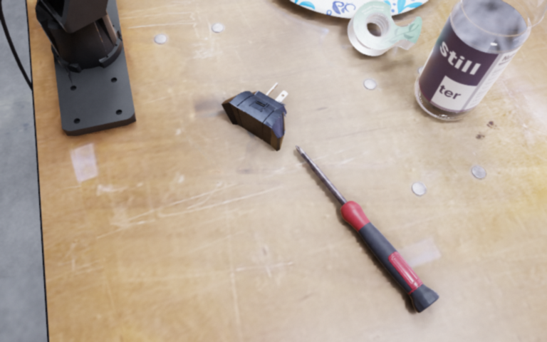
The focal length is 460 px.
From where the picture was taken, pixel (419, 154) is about 449 millimetres away.
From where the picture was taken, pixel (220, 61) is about 493 millimetres away.
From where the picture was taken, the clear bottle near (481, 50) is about 372 millimetres away.
